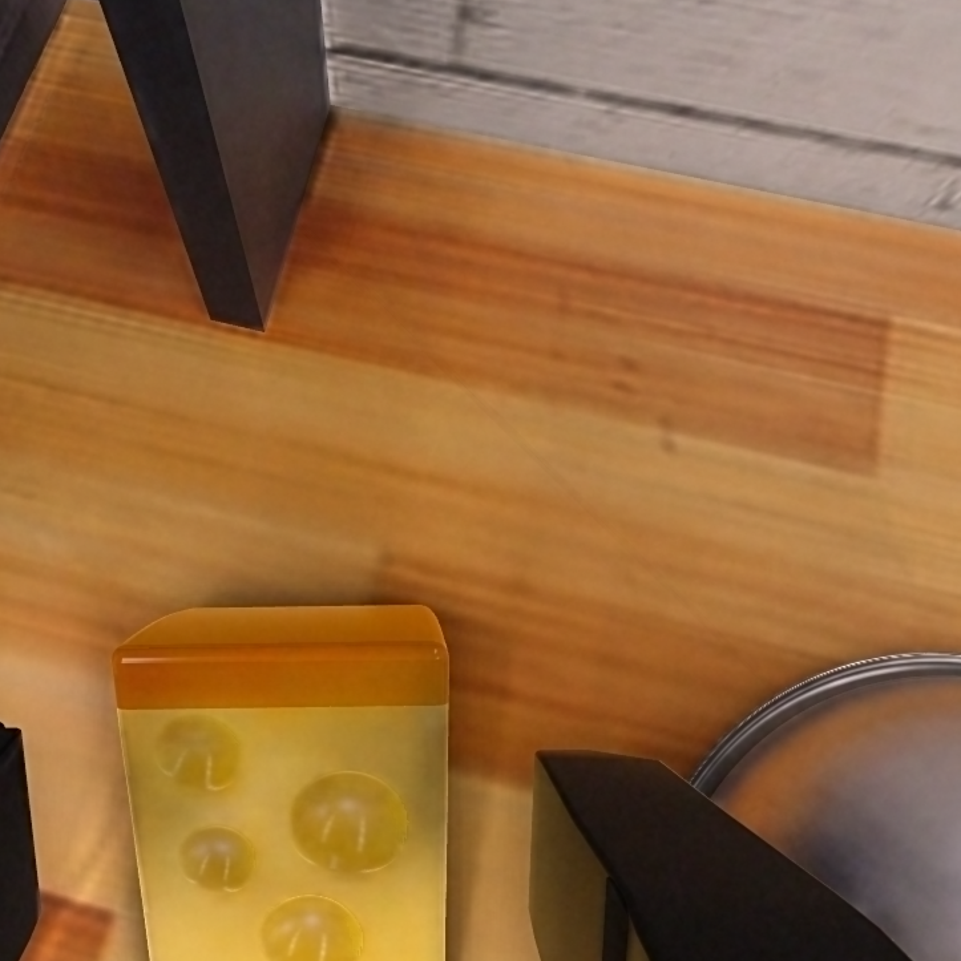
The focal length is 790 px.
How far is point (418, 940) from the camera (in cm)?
9.6
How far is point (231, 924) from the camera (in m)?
0.10
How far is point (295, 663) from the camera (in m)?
0.09
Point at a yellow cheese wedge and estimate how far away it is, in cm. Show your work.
Position in the image: (342, 855)
Edges: (132, 826), (446, 826)
Span in the image = 446 - 132 = 314 px
Physical span ≈ 3.6 cm
Distance from the camera = focal length · physical span / span in the image = 790 · 3.6 / 314 = 9.1 cm
